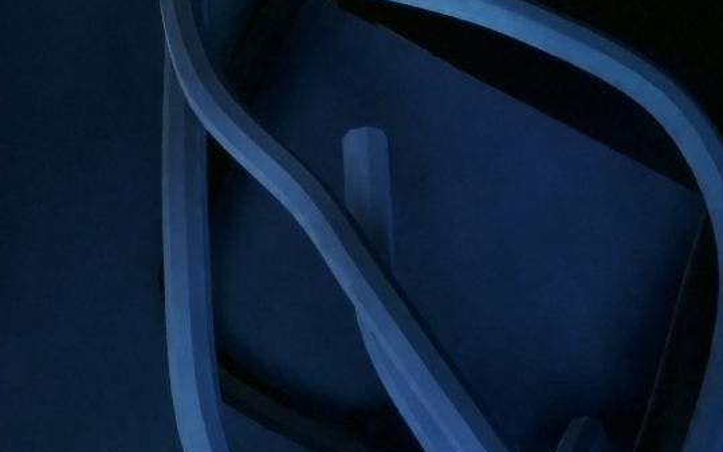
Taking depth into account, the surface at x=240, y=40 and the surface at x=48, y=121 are 3.7 centimetres apart.
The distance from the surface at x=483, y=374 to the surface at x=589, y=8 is 11.0 centimetres.
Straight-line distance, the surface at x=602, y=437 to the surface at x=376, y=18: 8.9 centimetres.
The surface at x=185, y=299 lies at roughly 28.4 centimetres from the camera.
